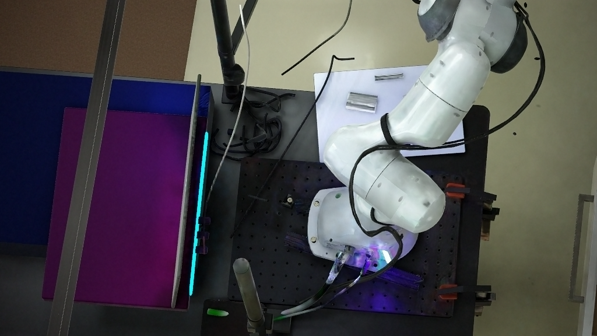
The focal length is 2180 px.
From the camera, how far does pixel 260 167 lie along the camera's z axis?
446.3cm

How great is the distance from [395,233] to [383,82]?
45.7 centimetres

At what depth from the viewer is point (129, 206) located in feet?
14.197

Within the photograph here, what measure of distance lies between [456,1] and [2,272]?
1118mm

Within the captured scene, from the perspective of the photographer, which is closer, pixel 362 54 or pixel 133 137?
pixel 133 137

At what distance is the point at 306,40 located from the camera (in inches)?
211.44

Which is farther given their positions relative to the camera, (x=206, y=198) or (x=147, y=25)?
(x=147, y=25)

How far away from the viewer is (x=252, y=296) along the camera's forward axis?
3836 millimetres

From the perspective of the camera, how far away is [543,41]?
534.2cm

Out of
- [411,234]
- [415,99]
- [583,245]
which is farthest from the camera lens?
[583,245]

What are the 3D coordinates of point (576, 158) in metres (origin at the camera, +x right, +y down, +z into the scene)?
(0.669, -0.023, 5.245)

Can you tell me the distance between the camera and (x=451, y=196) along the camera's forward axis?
14.508 ft

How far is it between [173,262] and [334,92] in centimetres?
51.9

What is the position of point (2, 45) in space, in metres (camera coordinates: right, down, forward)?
(-0.733, -0.304, 5.400)

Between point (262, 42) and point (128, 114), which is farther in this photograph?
point (262, 42)

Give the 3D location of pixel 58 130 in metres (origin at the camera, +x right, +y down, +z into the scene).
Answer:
(-0.485, -0.076, 4.410)

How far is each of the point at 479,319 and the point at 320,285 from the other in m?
0.850

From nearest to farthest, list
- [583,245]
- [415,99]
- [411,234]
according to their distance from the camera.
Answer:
[415,99]
[411,234]
[583,245]

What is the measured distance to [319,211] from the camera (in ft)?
14.368

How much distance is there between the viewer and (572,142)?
525.8 centimetres

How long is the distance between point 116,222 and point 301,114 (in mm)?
467

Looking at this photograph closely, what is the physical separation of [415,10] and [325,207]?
1180mm

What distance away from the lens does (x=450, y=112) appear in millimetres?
3972
